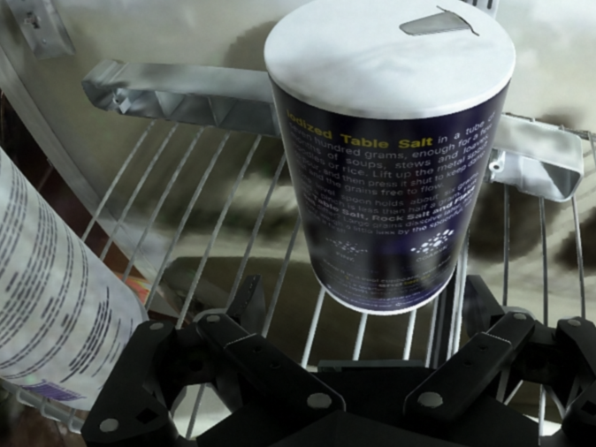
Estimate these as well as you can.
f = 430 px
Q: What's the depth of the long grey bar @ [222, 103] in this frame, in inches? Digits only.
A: 12.4
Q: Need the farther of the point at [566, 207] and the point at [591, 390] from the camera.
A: point at [566, 207]
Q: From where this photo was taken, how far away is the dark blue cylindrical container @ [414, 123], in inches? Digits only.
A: 4.3
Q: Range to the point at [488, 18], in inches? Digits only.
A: 5.3
